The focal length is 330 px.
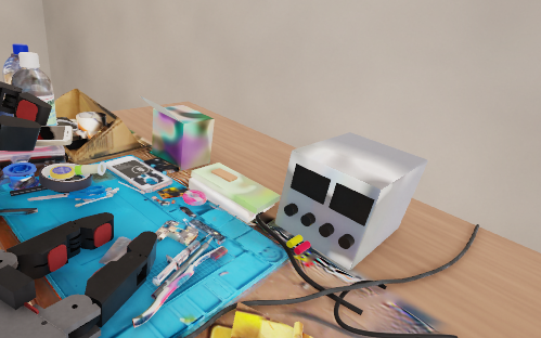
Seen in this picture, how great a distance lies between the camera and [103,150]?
0.739 m

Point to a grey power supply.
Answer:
[372,196]

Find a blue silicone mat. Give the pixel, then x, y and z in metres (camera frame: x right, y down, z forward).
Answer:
[187,298], at (-0.110, 0.171, 0.422)

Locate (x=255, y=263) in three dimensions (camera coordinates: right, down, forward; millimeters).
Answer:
(-25, 147, 512)

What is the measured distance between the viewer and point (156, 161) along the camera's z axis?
2.430 ft

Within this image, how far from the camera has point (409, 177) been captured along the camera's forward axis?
57.6 cm

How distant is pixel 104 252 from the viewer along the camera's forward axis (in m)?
0.462

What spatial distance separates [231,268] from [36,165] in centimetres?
44.6

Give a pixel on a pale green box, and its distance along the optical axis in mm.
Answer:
(252, 191), 647 mm

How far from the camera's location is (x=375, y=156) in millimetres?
603

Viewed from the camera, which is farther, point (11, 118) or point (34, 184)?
point (34, 184)

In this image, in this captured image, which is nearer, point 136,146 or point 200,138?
point 200,138

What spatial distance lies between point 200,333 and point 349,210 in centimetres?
27.6

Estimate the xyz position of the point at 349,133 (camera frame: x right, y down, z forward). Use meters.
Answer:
(0.156, -0.070, 0.702)

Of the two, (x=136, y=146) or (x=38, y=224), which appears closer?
(x=38, y=224)

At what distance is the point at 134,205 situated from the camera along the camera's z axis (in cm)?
58.6

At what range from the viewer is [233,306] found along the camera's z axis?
42.4 cm

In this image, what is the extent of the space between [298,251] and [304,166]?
0.450 feet

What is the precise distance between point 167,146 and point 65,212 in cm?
28.5

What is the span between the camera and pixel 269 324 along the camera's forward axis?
0.399 m
